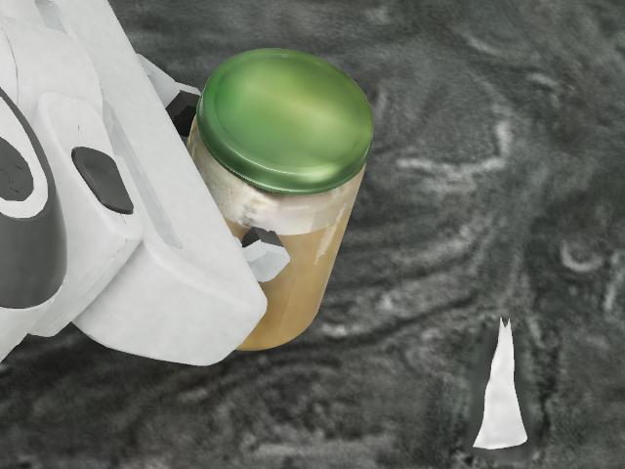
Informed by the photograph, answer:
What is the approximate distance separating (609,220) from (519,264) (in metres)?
0.064

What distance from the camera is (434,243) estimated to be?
130.6cm

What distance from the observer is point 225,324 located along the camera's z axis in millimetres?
1019

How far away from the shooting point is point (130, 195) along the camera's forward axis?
0.998m

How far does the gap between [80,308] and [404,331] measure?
1.016 feet

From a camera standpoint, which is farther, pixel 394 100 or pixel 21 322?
pixel 394 100

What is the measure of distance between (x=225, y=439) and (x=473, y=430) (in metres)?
0.124

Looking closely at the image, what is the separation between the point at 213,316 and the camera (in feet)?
3.319

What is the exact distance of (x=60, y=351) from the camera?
1.216 meters

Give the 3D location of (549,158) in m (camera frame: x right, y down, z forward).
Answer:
(0.127, -0.041, 1.360)

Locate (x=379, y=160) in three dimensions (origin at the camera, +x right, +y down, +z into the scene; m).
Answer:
(0.035, -0.039, 1.334)

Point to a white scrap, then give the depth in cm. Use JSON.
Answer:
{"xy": [498, 430], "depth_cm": 123.7}

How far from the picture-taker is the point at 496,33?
4.630 ft

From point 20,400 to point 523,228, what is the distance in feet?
0.960

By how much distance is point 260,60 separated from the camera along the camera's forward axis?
1.117 meters

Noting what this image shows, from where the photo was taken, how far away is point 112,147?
104.2 centimetres

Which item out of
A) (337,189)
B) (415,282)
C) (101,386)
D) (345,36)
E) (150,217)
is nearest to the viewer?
(150,217)

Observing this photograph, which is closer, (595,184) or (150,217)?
(150,217)
